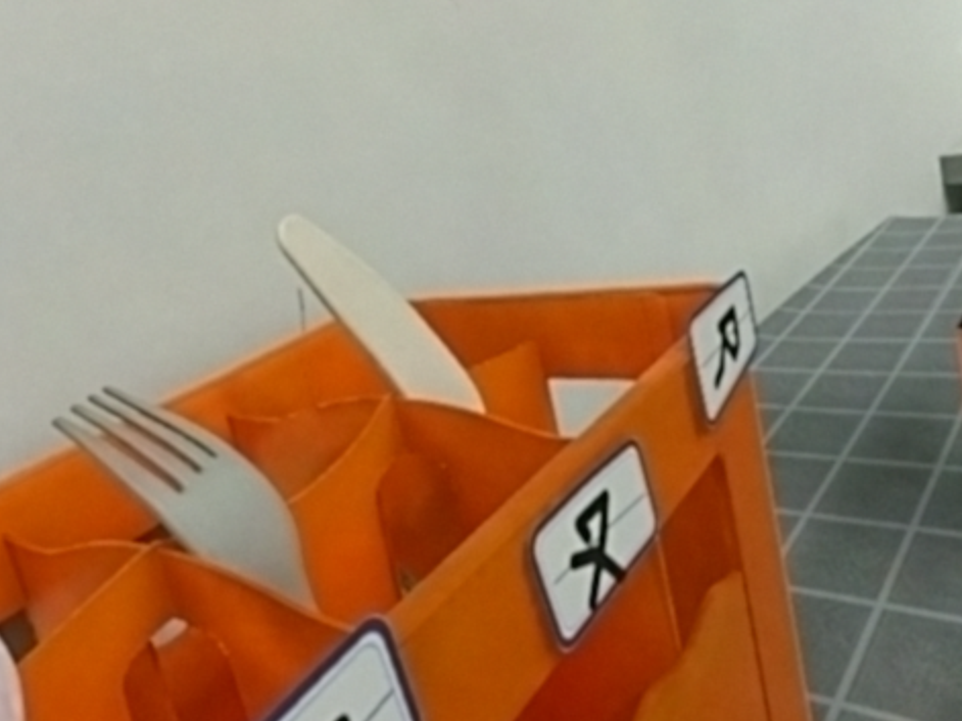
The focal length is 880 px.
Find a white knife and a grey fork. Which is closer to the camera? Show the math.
White knife: at (329, 278), depth ≈ 19.5 cm
Grey fork: at (231, 513), depth ≈ 15.7 cm
Compare the depths: 15.7 < 19.5
Closer to the camera: grey fork
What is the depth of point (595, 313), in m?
0.239
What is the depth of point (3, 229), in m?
0.235
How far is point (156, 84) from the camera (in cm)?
26.9
